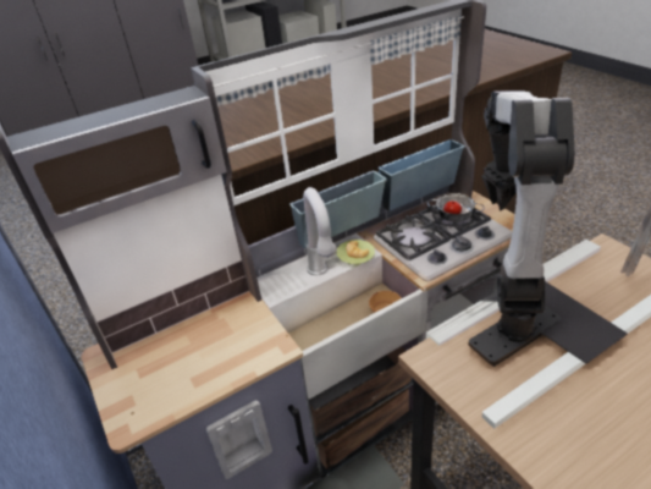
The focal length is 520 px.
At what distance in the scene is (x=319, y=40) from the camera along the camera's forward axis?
3.468 ft

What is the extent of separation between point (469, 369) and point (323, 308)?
413mm

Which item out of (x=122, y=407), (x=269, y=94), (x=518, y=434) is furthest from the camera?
(x=269, y=94)

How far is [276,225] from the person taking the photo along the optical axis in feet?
4.674

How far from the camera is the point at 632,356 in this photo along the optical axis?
3.292 feet

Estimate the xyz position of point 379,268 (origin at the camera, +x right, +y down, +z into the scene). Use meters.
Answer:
(0.138, 0.061, 1.338)

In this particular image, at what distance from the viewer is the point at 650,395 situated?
0.932 meters

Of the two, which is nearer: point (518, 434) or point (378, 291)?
point (518, 434)

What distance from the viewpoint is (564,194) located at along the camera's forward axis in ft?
7.841

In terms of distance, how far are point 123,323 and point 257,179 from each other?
466 mm

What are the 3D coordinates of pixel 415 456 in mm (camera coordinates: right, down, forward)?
(212, 497, 1224)

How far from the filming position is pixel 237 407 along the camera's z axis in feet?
3.491

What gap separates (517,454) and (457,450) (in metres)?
0.621

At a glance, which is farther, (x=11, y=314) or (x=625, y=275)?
(x=625, y=275)

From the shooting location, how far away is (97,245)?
0.990m

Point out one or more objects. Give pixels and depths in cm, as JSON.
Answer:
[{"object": "microwave door", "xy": [139, 164], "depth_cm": 91.7}, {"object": "metal pot", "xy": [465, 215], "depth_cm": 133.1}, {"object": "green plate", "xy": [341, 248], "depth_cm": 133.3}]

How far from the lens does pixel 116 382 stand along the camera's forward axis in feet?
3.491

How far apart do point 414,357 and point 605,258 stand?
1.824ft
